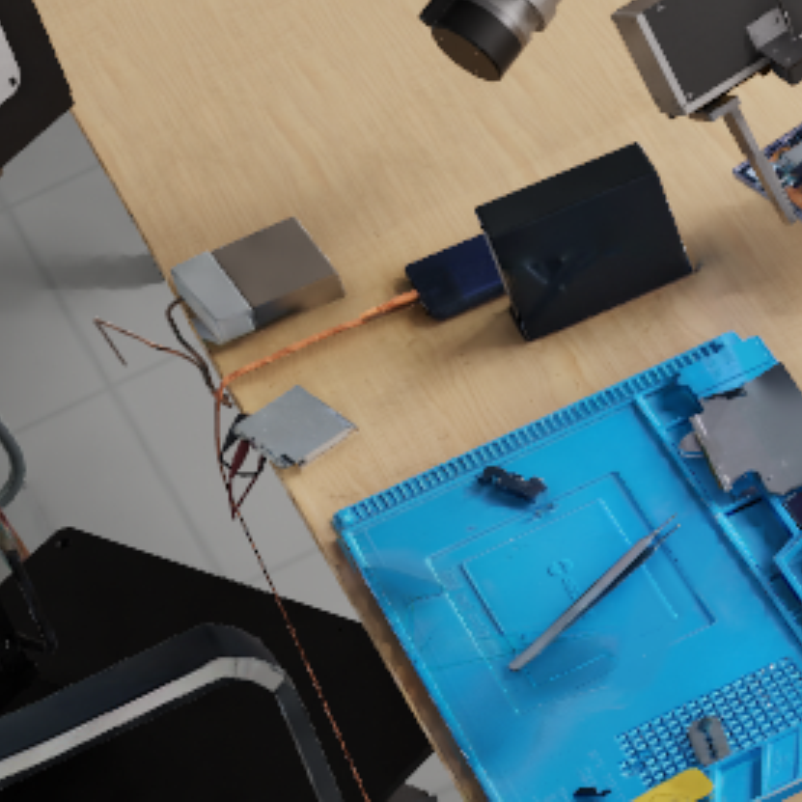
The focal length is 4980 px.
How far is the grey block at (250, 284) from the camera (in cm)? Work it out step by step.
True size: about 10.3 cm
Endpoints: (192, 309), (324, 253)
Size in the image = sqrt((324 - 192)^2 + (309 - 253)^2) = 143 px
Depth = focal length * true size / size in the image = 4980 * 10.3 / 143 = 358.7 cm
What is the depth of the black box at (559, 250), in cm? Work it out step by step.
True size: about 12.3 cm
Endpoints: (501, 274), (668, 206)
Size in the image = sqrt((668 - 501)^2 + (274 - 206)^2) = 180 px
Depth = focal length * true size / size in the image = 4980 * 12.3 / 180 = 340.3 cm
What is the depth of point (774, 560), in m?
3.127
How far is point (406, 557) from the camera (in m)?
3.262
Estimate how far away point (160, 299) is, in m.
4.997
